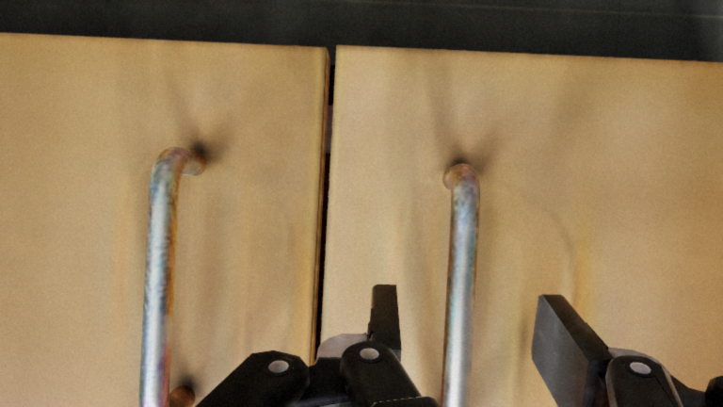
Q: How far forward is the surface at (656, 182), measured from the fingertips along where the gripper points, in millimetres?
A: 69mm
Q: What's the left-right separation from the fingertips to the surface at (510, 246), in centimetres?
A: right by 2.9cm
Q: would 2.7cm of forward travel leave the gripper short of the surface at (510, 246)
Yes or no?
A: yes
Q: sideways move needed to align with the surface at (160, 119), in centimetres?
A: left by 11.4cm
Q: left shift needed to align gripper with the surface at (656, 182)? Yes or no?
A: no
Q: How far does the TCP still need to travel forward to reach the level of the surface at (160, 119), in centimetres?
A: 7.9cm
